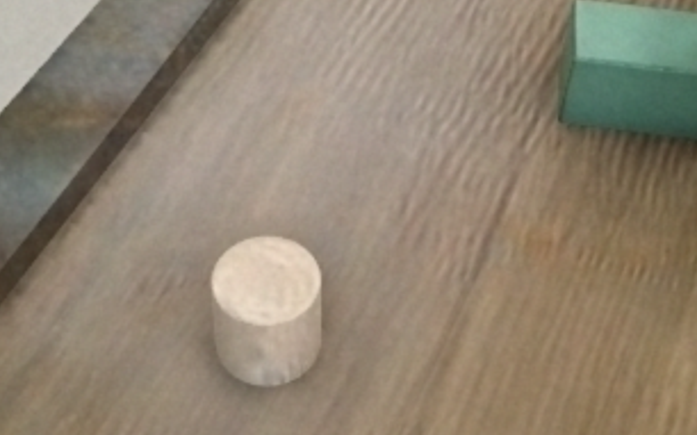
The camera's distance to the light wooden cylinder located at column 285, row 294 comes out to 31.1cm.
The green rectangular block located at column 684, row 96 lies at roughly 37.8cm from the camera.
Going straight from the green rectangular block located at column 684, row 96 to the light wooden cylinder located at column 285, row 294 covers 15.4cm.
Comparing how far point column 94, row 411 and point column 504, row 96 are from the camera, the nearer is point column 94, row 411.
